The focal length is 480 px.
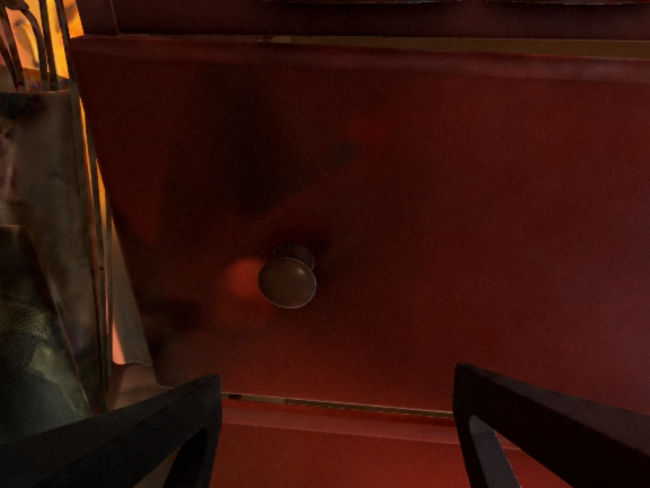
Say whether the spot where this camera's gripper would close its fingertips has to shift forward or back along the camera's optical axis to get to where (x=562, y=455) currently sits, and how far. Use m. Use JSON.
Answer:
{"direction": "back", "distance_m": 0.056}

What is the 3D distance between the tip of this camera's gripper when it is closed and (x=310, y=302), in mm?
130

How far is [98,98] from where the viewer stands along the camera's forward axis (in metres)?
0.209

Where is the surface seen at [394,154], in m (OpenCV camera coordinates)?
(0.031, -0.039, 0.209)

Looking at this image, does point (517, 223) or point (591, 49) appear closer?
point (517, 223)

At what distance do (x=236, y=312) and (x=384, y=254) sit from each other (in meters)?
0.090

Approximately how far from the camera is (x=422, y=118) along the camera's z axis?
0.200 meters

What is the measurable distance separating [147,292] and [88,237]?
2.128ft

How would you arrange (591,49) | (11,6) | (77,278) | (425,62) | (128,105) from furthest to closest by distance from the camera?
(77,278), (11,6), (591,49), (128,105), (425,62)

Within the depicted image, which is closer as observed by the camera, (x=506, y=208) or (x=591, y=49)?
(x=506, y=208)

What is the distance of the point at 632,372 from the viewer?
259 millimetres

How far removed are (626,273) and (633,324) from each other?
0.110ft

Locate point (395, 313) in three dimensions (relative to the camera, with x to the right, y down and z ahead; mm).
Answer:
(38, 37, 254)

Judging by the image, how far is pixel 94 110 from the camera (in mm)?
212

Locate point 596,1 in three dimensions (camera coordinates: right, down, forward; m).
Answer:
(0.097, -0.086, 0.168)

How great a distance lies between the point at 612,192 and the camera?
208 millimetres

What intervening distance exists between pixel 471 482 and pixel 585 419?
0.171 ft

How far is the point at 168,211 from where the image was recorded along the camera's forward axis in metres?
0.235

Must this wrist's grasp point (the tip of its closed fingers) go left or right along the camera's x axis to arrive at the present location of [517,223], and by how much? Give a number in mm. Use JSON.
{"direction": "right", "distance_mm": 86}

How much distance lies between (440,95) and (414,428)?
21.1 centimetres

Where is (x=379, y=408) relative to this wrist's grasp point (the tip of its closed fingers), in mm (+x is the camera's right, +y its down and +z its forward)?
(63, 161, 451)

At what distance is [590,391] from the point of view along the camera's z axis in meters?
0.269

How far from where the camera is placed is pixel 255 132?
21.0cm

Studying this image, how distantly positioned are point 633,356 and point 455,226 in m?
0.128

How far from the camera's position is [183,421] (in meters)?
0.096

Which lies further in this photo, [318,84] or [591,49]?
[591,49]

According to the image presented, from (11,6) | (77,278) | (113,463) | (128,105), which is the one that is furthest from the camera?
(77,278)
